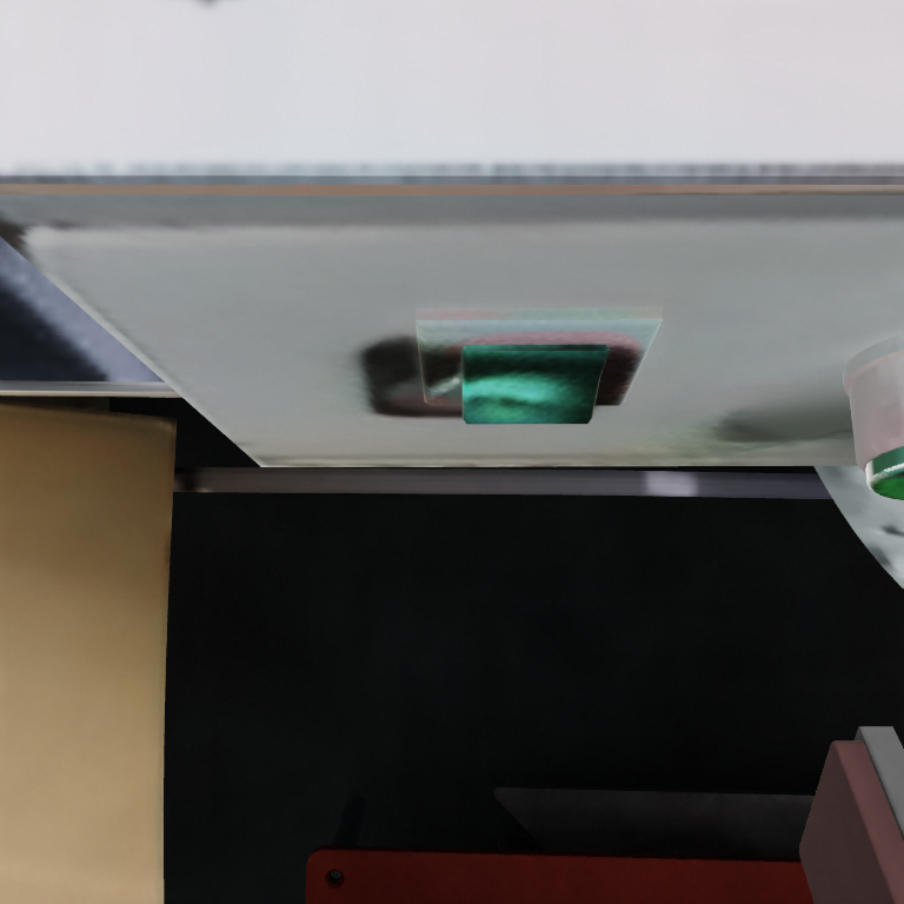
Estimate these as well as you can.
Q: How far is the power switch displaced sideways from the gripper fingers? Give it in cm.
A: 1.4 centimeters right
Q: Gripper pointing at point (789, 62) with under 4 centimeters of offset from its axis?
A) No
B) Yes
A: A)
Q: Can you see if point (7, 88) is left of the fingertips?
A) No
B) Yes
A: B)
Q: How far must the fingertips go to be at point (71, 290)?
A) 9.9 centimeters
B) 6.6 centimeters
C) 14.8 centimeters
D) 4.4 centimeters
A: B)
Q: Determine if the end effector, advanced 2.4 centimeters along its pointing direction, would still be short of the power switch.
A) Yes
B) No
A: A)
